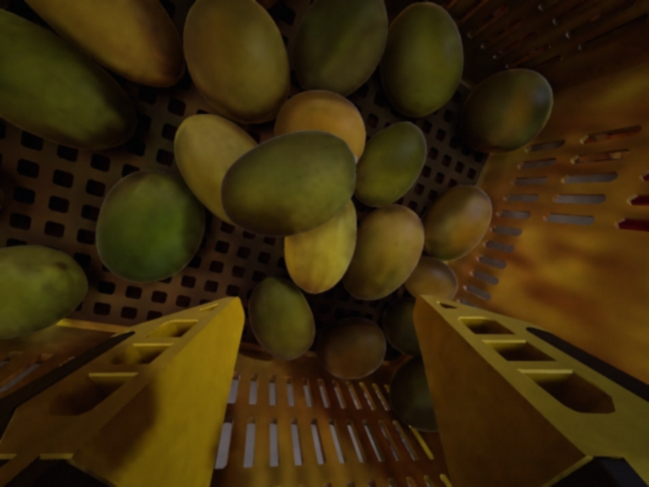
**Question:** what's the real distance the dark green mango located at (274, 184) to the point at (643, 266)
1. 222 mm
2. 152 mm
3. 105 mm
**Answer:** 1. 222 mm

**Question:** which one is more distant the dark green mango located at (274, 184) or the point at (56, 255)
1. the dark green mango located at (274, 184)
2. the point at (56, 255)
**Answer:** 2. the point at (56, 255)

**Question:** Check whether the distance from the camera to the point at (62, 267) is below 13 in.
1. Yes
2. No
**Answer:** 1. Yes

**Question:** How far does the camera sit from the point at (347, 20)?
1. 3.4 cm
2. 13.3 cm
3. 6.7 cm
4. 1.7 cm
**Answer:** 2. 13.3 cm

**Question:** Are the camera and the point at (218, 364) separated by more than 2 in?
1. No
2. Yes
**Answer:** 2. Yes

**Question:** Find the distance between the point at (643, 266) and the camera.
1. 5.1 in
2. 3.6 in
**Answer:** 1. 5.1 in

